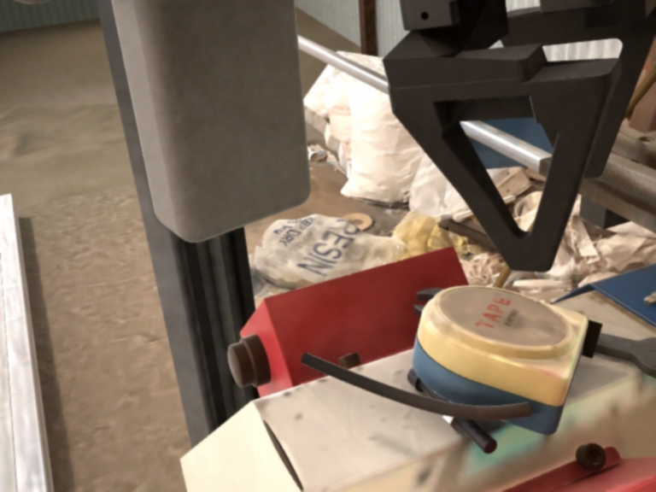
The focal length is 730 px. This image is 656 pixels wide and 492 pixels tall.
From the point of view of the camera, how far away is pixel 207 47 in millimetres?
695

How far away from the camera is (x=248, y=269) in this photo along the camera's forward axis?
0.96 metres

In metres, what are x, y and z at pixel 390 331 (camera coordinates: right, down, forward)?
(0.030, 0.041, 0.351)

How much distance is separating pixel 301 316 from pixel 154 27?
1.385ft

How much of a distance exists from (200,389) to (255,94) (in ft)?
1.50

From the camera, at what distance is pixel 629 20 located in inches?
9.58

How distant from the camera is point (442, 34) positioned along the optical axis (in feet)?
0.78

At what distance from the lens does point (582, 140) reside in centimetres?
21.2

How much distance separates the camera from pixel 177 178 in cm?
73.4

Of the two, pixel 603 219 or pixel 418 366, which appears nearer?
pixel 418 366

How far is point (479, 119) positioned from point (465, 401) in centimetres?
9.7

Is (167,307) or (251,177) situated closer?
(251,177)

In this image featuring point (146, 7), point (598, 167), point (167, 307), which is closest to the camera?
point (598, 167)

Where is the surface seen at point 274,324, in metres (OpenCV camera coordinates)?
(-0.025, 0.036, 0.337)

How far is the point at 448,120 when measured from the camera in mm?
231

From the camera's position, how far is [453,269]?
1.220ft

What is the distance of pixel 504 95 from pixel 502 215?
0.05 meters
